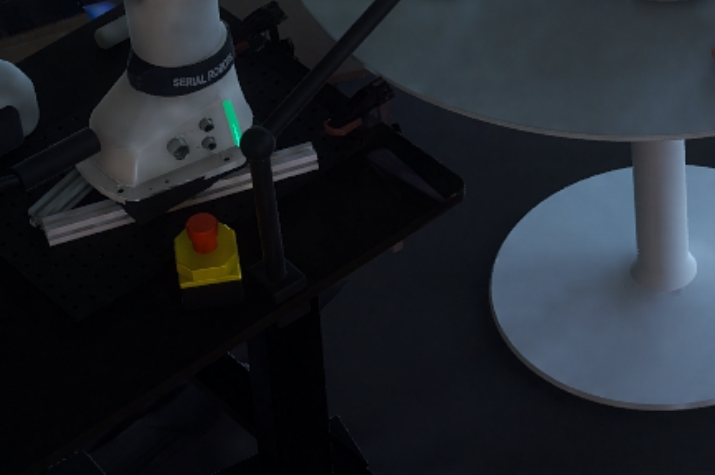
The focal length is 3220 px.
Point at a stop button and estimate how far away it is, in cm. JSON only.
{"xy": [198, 261], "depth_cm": 374.5}
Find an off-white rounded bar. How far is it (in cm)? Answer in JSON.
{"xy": [111, 38], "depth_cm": 415.0}
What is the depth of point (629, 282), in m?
4.764
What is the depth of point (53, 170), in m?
3.822
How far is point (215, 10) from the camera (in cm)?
381.8
